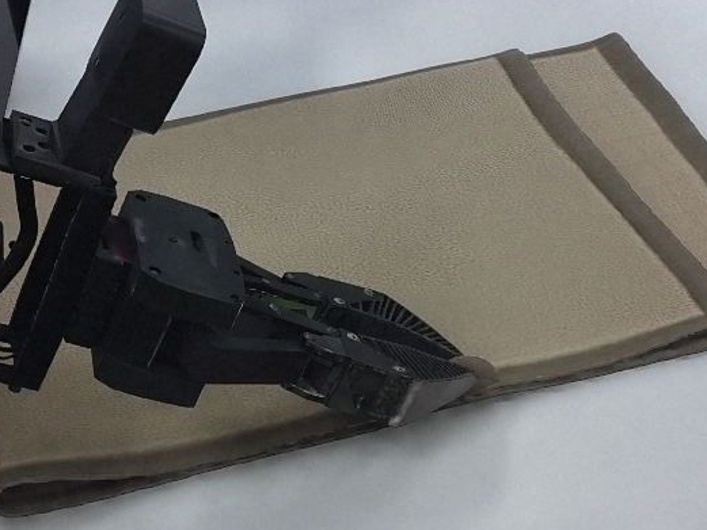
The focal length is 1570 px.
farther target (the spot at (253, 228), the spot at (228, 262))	the spot at (253, 228)
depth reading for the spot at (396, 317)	72.2 centimeters
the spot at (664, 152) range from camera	89.6 centimeters
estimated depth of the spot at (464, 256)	82.0 centimeters
